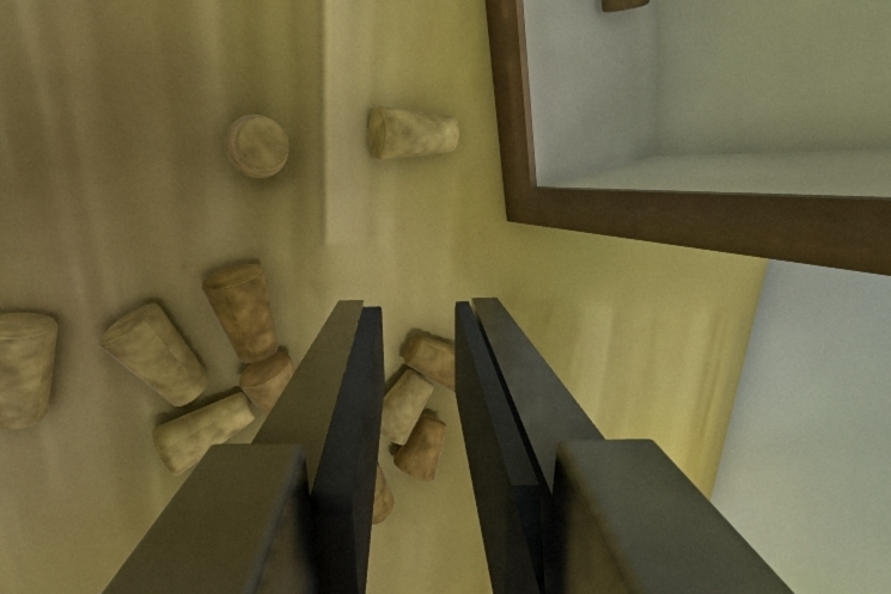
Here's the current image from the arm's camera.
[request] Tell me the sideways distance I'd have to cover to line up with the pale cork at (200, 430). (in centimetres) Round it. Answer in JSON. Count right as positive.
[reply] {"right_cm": -8}
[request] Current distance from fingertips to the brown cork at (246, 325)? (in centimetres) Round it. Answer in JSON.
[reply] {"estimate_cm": 11}
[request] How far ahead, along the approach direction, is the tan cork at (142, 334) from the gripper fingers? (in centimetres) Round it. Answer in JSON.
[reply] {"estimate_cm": 7}
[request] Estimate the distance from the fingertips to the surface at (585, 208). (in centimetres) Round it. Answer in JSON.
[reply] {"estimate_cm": 12}
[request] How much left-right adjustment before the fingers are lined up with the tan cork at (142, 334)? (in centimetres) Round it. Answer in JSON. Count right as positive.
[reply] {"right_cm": -9}
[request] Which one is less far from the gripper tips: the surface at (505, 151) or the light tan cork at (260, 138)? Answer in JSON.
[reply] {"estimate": "light tan cork at (260, 138)"}
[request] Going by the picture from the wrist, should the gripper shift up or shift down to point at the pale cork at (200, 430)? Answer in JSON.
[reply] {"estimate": "down"}
